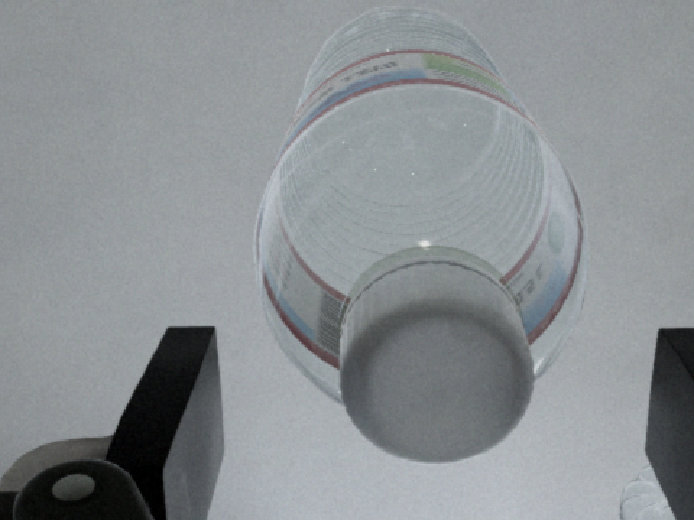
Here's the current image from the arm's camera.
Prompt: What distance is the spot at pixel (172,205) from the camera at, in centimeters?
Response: Roughly 34.7 centimeters.

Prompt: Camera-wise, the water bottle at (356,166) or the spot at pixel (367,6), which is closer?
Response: That's the water bottle at (356,166).

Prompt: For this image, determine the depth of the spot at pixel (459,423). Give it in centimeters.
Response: Roughly 13.9 centimeters.

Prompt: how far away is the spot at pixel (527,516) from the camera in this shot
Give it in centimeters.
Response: I'd say 49.5 centimeters.

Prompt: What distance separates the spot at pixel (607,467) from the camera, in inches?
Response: Around 18.8 inches.

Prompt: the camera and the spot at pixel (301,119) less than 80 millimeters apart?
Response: no

